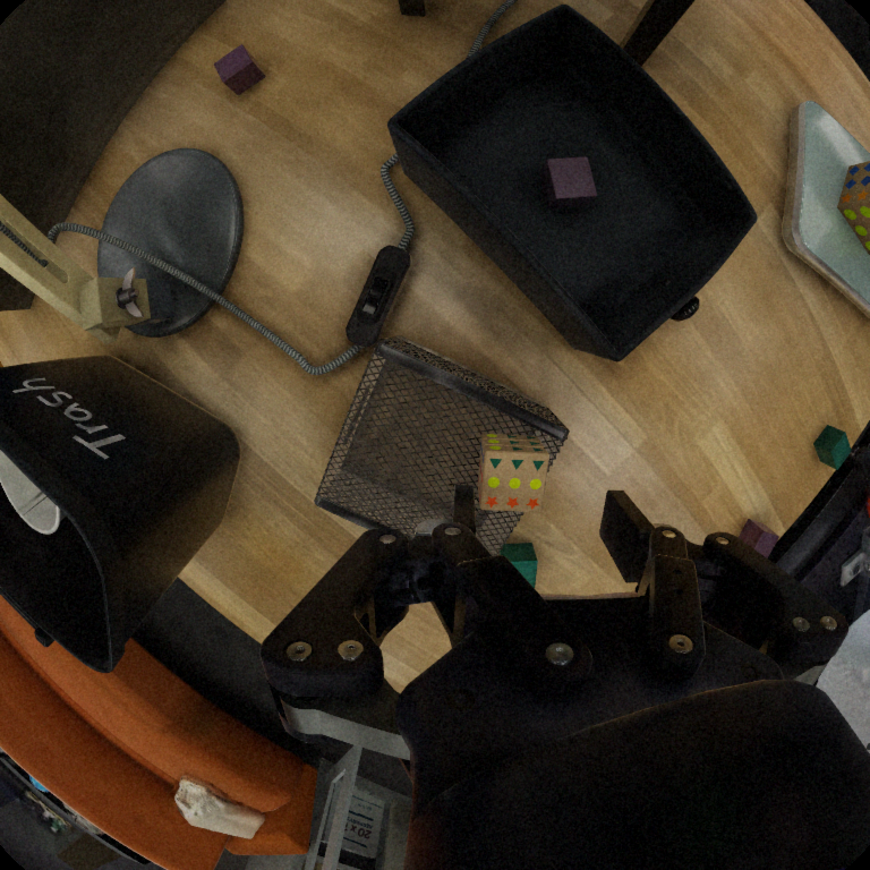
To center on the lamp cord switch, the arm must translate left.
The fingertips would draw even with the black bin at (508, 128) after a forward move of 3.8 inches.
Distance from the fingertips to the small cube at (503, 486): 0.9 inches.
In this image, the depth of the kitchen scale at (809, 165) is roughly 6.7 inches.
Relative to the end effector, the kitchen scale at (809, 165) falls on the right.
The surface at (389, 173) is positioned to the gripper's left.
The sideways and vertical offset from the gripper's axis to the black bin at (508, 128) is 0.2 inches left and 7.9 inches up.
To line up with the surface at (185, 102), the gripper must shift left.
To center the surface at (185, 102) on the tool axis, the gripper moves 9.8 inches left and 10.6 inches up.
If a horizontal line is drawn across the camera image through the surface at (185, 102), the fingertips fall below it.
